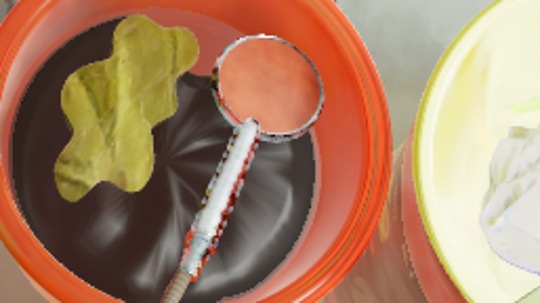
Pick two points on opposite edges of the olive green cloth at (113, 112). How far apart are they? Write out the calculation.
Actual size ~ 16.3 cm
Edge pixels: (79, 199), (151, 20)
Apparent size = sqrt((151 - 79)**2 + (199 - 20)**2) = 193 px
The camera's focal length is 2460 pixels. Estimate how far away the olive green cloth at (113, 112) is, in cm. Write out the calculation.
Depth = focal length * actual size / apparent size = 2460 * 16.3 / 193 = 207.8 cm
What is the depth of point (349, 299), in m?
2.114
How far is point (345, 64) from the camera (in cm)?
197.3
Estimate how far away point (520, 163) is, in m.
1.888
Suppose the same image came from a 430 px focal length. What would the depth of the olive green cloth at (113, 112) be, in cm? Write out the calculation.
Depth = focal length * actual size / apparent size = 430 * 16.3 / 193 = 36.3 cm
